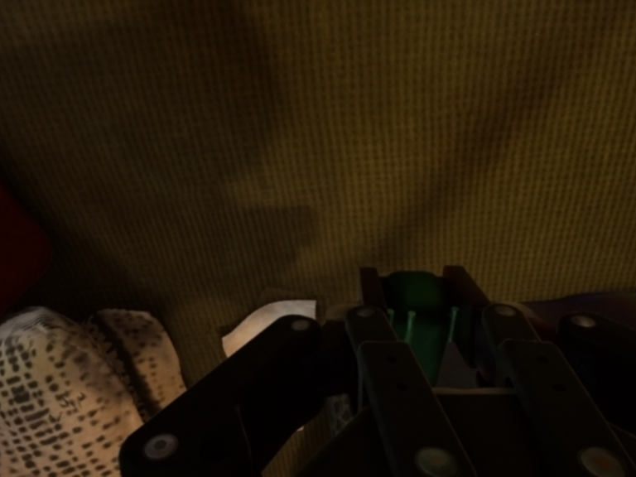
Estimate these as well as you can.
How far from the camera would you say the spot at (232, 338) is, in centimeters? 39.7 cm
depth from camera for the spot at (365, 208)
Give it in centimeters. 34.8 cm
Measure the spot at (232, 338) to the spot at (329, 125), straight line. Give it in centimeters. 21.2 cm
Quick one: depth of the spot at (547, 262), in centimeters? 37.8 cm
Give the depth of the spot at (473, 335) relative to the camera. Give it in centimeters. 13.3 cm
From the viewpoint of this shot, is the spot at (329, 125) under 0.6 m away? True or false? true
